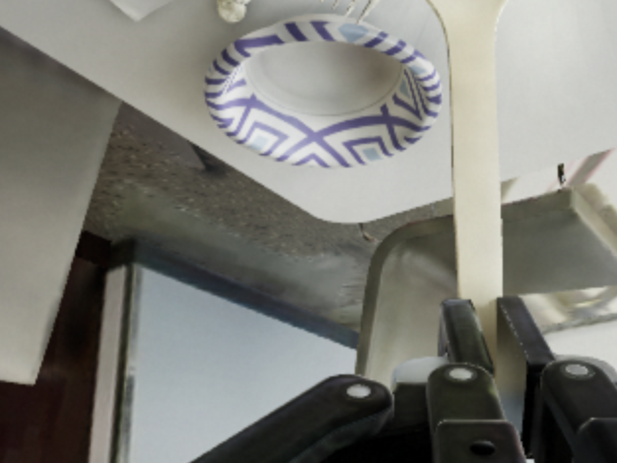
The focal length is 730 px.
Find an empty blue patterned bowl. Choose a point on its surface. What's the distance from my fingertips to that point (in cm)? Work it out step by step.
Where the fingertips would meet: pixel (477, 336), depth ≈ 17.4 cm
Empty blue patterned bowl: pixel (342, 69), depth ≈ 47.8 cm
Forward = object depth - fingertip depth = 47.8 - 17.4 = 30.4 cm
Right of the fingertips ≈ -5.0 cm
Down from the fingertips ≈ -16.2 cm
Straight-line distance = sqrt(forward^2 + right^2 + down^2) = sqrt(30.4^2 + (-5.0)^2 + (-16.2)^2) = 34.8 cm
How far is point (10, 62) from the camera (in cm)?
89.5
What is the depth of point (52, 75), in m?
0.93
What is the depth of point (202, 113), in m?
0.52
